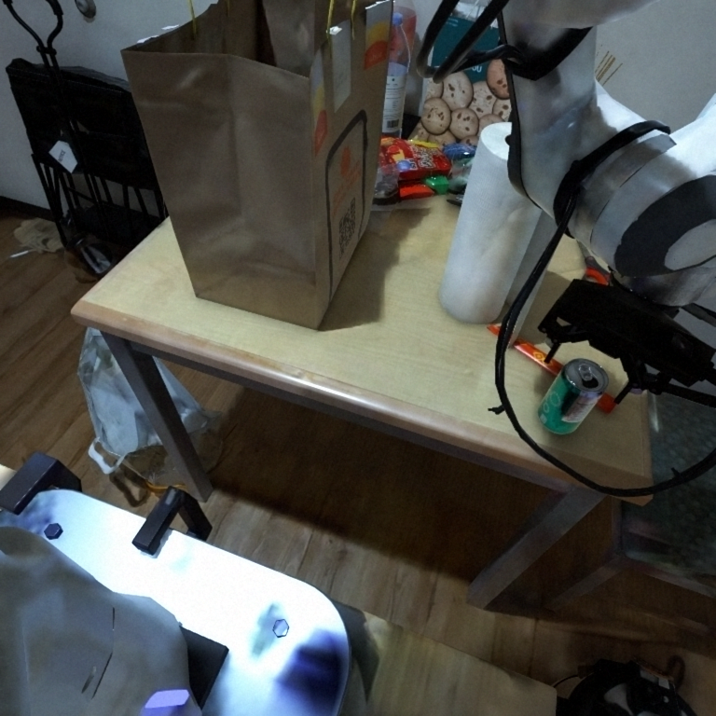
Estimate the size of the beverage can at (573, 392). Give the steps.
Physical size ≈ 11.1 cm
Edge pixels: (545, 428), (596, 363)
Apparent size = √((596 - 545)² + (428 - 363)²) = 83 px
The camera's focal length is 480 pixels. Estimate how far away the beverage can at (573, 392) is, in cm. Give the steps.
Distance from the camera = focal length × physical size / apparent size = 480 × 11.1 / 83 = 64.2 cm
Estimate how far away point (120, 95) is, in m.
1.277
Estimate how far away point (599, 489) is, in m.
0.483
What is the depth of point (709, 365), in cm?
41.1
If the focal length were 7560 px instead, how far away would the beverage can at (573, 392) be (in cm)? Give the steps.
Distance from the camera = focal length × physical size / apparent size = 7560 × 11.1 / 83 = 1011.0 cm
